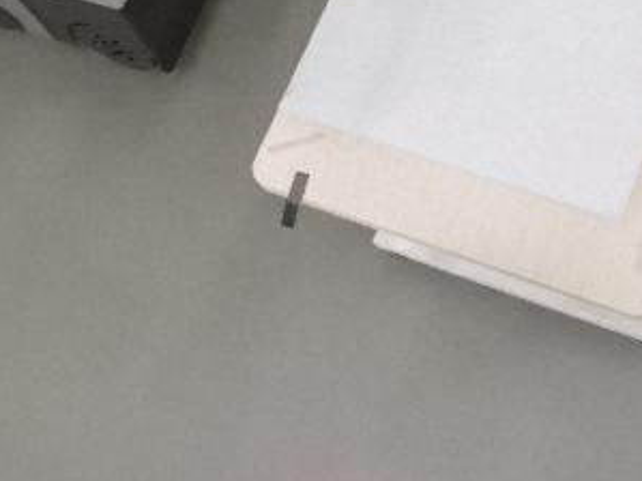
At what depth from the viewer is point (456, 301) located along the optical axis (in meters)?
2.385

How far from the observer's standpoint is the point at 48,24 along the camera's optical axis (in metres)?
2.642

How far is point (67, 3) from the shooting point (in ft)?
8.084

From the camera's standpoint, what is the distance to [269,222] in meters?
2.528

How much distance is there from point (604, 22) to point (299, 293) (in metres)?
0.902

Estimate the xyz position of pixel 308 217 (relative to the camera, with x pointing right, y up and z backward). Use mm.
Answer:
(-25, 44, -2511)

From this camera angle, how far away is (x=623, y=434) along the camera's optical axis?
2238 mm

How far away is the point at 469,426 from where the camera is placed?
230.6 centimetres

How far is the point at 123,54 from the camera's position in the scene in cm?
263.7

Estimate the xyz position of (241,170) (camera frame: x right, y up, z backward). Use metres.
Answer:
(-0.157, 0.138, -2.580)

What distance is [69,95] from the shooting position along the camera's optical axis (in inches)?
107.77

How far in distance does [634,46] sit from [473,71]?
0.216m

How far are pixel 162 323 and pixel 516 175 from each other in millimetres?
993

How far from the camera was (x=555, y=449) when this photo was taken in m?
2.257

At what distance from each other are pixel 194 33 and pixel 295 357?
2.432ft

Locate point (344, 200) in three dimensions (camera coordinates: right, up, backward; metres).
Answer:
(0.032, 0.054, -1.789)
